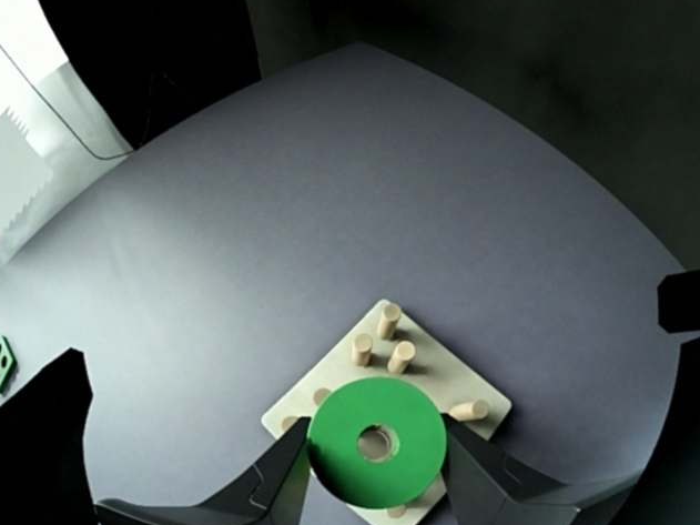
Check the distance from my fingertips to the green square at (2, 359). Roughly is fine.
The green square at (2, 359) sits 0.35 m from the gripper's fingertips.

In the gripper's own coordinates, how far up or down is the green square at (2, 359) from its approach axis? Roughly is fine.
The gripper's vertical error to the green square at (2, 359), expressed in its own frame, is 0.05 m down.

